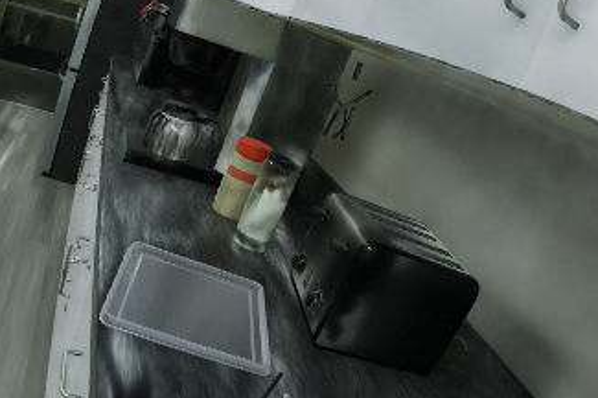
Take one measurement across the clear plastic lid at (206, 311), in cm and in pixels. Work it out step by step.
Actual size ~ 23.6 cm
Edge pixels: (114, 281), (266, 331)
Size in the image = sqrt((266 - 114)**2 + (331 - 281)**2) = 160 px
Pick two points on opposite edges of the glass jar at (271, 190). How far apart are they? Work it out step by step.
Actual size ~ 19.8 cm
Edge pixels: (247, 248), (287, 155)
Size in the image = sqrt((287 - 247)**2 + (248 - 155)**2) = 101 px
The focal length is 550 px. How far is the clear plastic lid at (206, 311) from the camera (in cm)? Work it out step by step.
Distance from the camera = focal length * actual size / size in the image = 550 * 23.6 / 160 = 81.1 cm
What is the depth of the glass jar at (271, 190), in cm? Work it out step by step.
Distance from the camera = focal length * actual size / size in the image = 550 * 19.8 / 101 = 107.8 cm
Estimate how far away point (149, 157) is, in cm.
130.1
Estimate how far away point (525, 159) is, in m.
0.850
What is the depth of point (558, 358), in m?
0.702
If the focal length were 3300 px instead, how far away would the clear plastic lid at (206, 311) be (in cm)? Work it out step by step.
Distance from the camera = focal length * actual size / size in the image = 3300 * 23.6 / 160 = 486.8 cm
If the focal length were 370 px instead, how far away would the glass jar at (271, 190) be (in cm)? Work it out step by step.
Distance from the camera = focal length * actual size / size in the image = 370 * 19.8 / 101 = 72.5 cm
